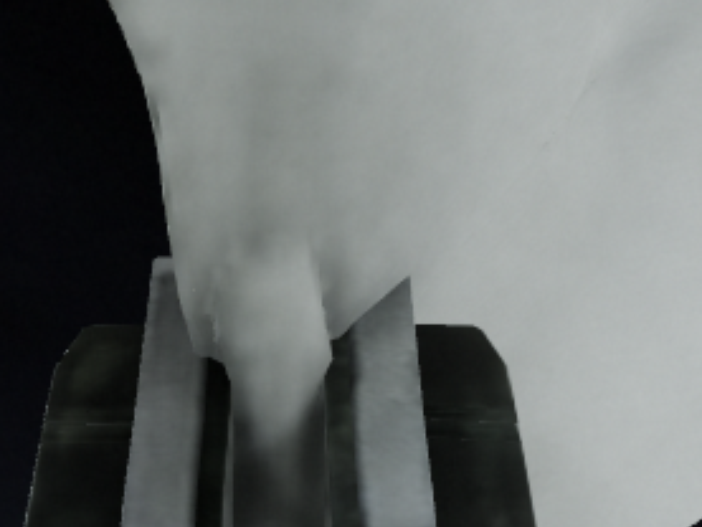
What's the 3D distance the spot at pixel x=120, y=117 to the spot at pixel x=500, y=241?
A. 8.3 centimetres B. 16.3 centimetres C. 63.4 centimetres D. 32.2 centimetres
A
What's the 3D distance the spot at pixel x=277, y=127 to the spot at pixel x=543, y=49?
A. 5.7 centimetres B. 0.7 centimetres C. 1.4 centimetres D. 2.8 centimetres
D
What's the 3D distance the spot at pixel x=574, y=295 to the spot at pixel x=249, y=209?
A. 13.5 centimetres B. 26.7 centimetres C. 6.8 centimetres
C
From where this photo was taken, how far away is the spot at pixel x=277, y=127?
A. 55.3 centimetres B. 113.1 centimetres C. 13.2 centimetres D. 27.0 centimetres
C
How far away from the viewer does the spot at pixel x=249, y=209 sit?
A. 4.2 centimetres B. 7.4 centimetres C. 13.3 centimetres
C
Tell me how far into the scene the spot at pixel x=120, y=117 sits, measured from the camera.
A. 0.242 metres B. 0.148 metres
A
